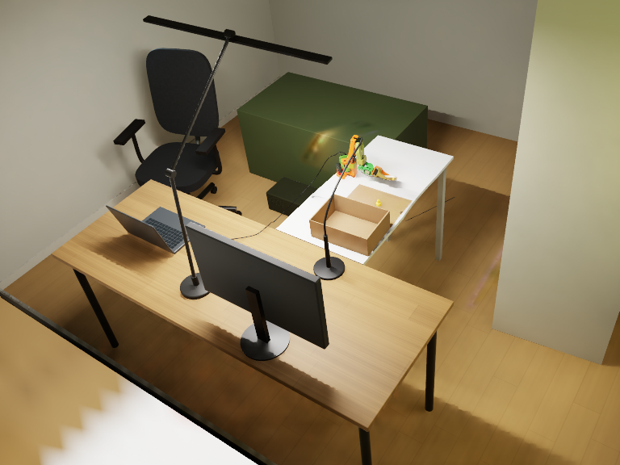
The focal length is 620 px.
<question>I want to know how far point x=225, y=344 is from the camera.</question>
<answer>2.48 metres</answer>
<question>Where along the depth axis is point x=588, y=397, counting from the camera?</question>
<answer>2.95 metres</answer>
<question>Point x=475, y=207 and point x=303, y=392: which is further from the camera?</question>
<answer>point x=475, y=207</answer>
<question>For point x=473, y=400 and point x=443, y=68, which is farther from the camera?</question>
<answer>point x=443, y=68</answer>
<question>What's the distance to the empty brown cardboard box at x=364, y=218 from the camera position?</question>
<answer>2.95 metres</answer>
